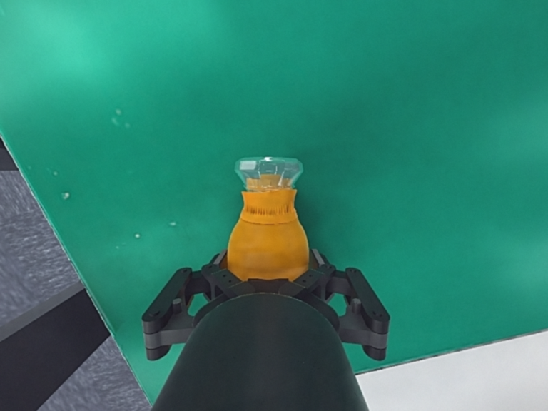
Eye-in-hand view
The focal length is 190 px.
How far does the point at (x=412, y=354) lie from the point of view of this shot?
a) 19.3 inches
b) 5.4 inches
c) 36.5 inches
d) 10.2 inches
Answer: d
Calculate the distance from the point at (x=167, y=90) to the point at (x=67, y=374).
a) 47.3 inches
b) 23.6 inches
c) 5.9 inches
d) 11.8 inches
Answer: b
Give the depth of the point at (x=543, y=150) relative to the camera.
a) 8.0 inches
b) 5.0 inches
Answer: a
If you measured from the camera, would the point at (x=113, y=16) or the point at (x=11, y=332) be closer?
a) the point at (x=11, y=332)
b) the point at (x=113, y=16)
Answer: b
